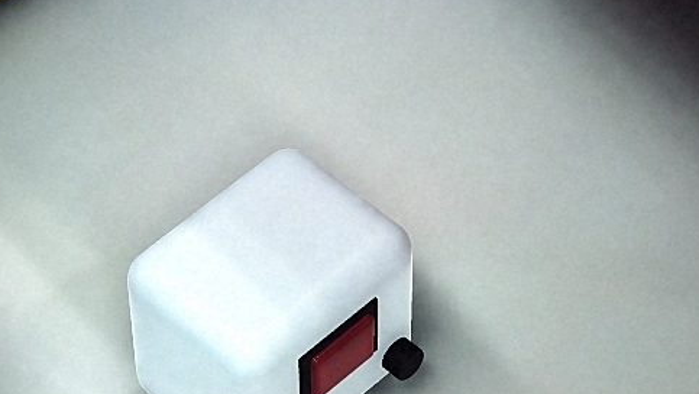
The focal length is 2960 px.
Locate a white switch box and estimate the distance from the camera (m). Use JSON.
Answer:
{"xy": [225, 320], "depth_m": 0.473}

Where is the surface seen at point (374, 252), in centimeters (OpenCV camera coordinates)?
(0.4, 0.9, 48.2)

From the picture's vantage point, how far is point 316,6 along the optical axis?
0.566m

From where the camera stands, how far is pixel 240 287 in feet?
1.564

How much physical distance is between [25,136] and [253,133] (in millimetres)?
42

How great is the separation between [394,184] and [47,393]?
0.250ft

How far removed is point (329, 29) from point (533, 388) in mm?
91

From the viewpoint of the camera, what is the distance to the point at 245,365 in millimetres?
470

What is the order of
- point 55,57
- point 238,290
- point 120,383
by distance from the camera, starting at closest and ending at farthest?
point 238,290 → point 120,383 → point 55,57

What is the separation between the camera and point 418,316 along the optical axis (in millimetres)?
518

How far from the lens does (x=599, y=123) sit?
546 millimetres

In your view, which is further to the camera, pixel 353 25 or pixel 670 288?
pixel 353 25

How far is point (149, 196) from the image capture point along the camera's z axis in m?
0.536

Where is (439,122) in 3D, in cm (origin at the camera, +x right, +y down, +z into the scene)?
(1.7, -1.4, 54.7)

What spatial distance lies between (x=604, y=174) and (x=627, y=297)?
2.8 cm

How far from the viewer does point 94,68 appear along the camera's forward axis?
55.6 cm

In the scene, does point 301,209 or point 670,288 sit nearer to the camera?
point 301,209

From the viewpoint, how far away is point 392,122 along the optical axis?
54.7 centimetres
